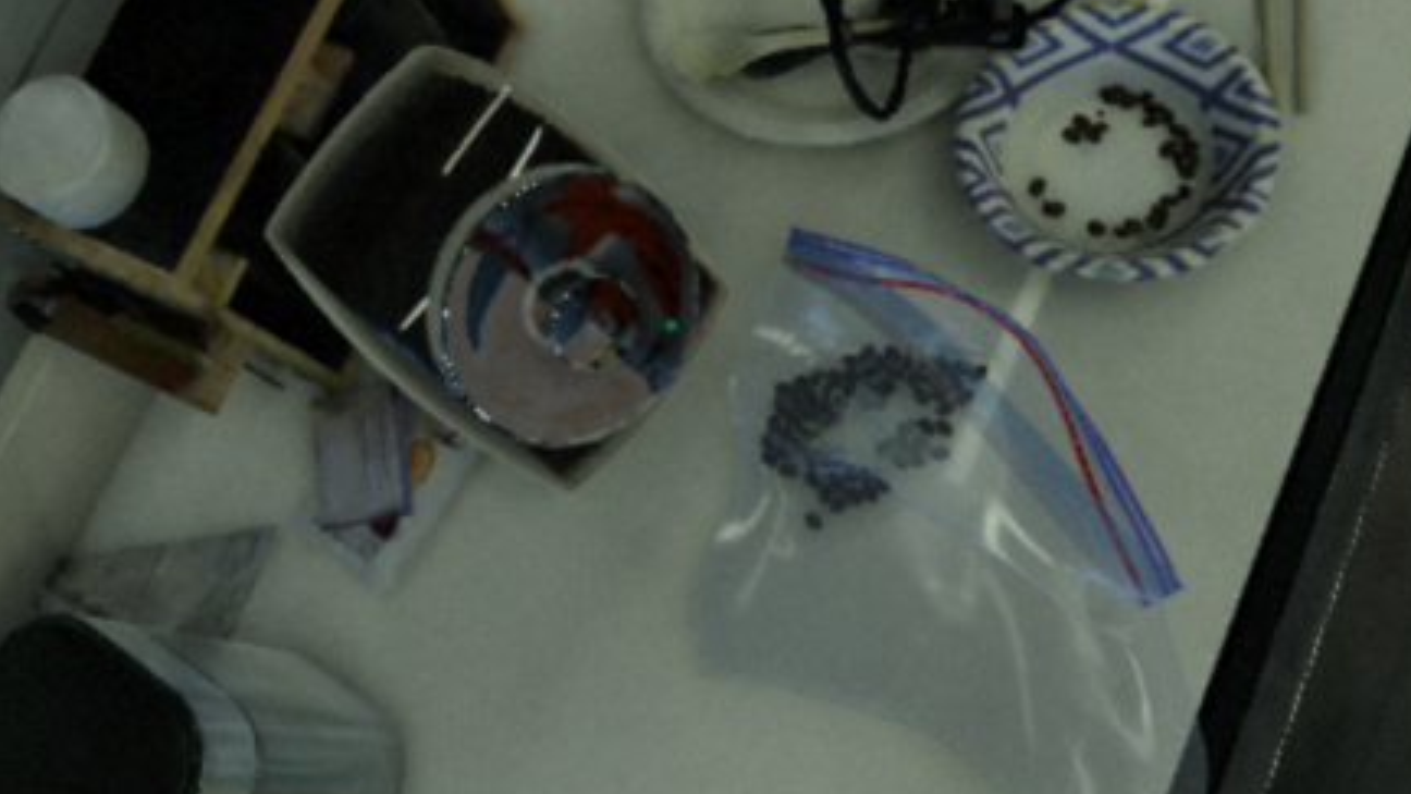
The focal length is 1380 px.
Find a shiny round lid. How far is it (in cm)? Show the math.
Position in the image: (527, 341)
Edges: (462, 404), (662, 204)
Apparent size = √((662 − 462)² + (404 − 204)²) = 283 px
Real size ≈ 12.8 cm
Distance from the camera = focal length × real size ÷ apparent size = 1380 × 12.8 ÷ 283 = 62.4 cm
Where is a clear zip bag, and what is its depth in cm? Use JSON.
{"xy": [1020, 648], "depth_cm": 61.6}
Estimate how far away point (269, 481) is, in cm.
82.0
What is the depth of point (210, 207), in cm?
65.9
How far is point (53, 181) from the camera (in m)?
0.639
